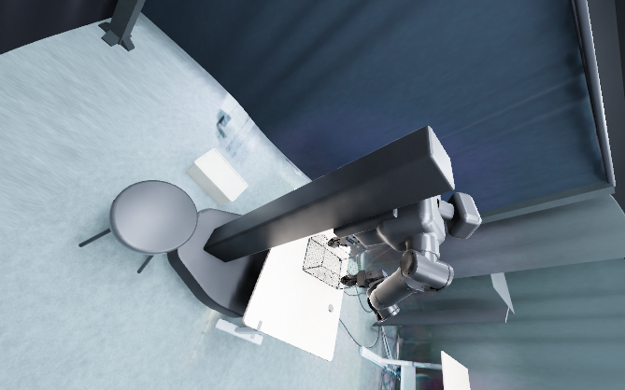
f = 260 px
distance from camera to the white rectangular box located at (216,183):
1.77 meters
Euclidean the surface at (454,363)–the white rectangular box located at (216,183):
2.46 meters
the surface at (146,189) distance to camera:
1.22 meters
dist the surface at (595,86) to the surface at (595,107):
0.14 meters
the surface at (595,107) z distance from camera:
1.32 meters
